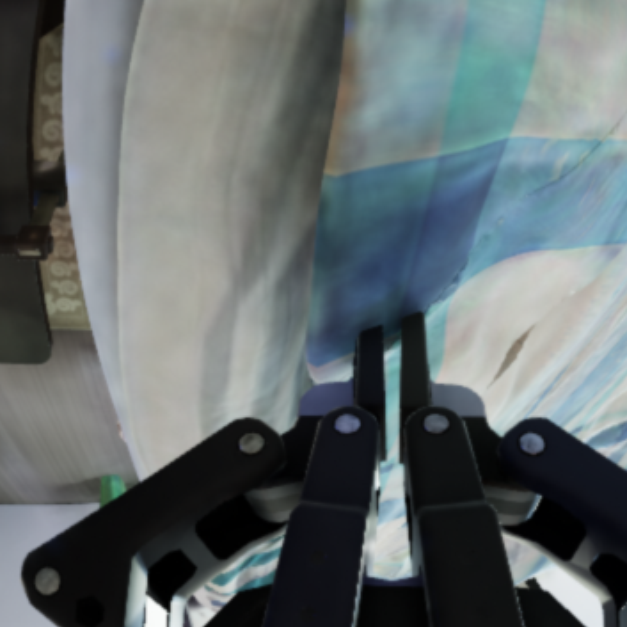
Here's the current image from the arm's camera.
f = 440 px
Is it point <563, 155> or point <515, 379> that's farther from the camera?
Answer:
Point <515, 379>.
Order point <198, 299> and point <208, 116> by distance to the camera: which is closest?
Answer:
Point <208, 116>.
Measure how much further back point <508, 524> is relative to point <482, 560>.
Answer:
2.8 cm.
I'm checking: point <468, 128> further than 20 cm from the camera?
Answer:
No.
